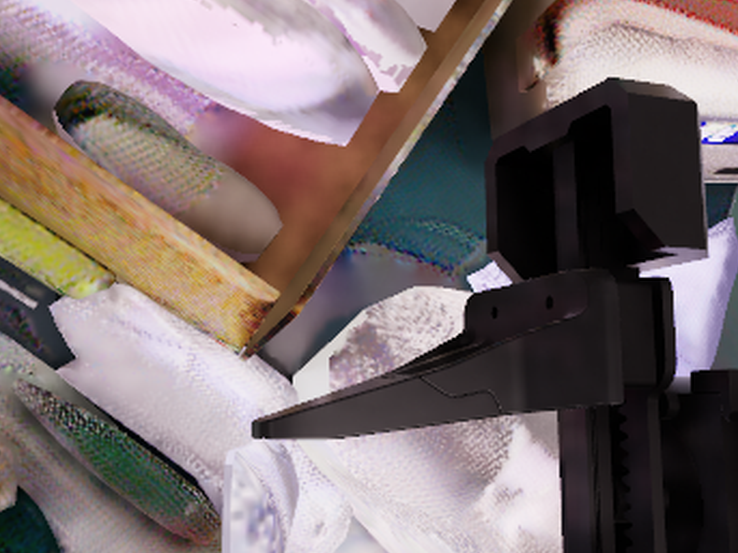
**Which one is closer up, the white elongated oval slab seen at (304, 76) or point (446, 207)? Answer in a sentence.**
The white elongated oval slab seen at (304, 76) is closest.

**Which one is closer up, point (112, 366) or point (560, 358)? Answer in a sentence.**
Point (560, 358) is closest.

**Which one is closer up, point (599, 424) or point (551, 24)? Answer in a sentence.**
Point (599, 424) is closest.

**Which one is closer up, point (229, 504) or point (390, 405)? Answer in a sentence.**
Point (229, 504) is closest.

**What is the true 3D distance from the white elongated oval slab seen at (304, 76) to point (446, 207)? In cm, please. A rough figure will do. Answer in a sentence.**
It's about 11 cm.

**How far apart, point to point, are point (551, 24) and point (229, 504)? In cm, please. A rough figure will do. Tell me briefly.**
approx 30 cm

